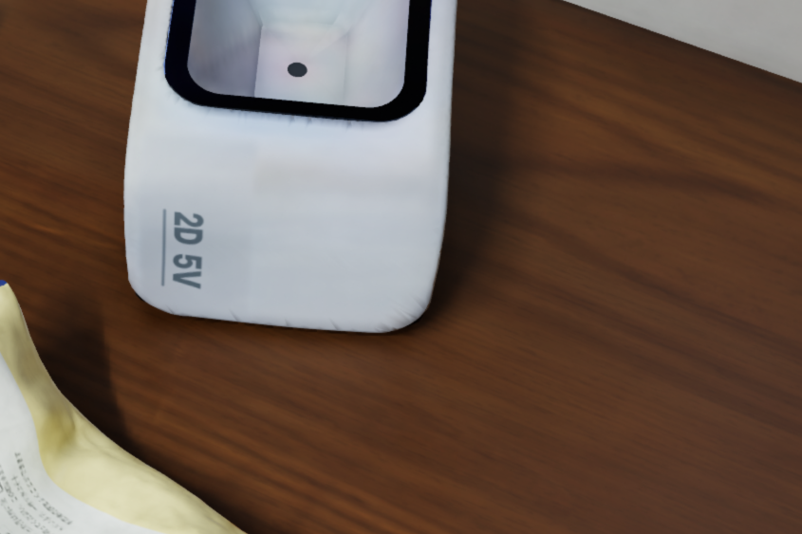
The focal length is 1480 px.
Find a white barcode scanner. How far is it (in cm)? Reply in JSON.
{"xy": [316, 49], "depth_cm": 45.7}
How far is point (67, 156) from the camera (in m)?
0.477
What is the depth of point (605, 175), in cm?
49.6
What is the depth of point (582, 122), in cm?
51.4
